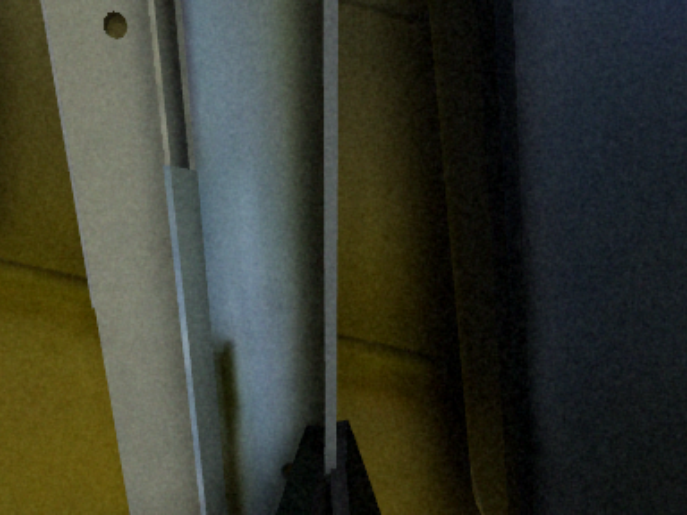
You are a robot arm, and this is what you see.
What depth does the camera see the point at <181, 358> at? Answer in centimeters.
8.2 centimeters
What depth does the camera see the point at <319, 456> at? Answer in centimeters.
6.6 centimeters
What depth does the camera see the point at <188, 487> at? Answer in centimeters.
9.1 centimeters
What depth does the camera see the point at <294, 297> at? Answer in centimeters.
7.9 centimeters
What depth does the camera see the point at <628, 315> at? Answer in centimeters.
5.2 centimeters
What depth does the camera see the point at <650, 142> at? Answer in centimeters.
4.6 centimeters
